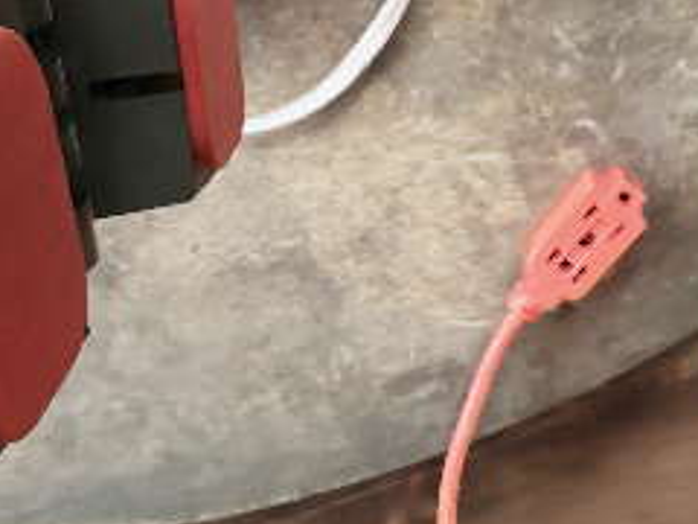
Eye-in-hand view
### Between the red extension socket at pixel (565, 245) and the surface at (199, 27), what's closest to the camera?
the surface at (199, 27)

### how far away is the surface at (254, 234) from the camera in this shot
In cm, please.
35.6 centimeters

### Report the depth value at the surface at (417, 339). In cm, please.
36.6 centimeters

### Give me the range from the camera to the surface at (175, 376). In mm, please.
389 millimeters

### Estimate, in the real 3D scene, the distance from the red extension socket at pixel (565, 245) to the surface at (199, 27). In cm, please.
20.7 centimeters

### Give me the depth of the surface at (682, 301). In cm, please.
34.2 centimeters

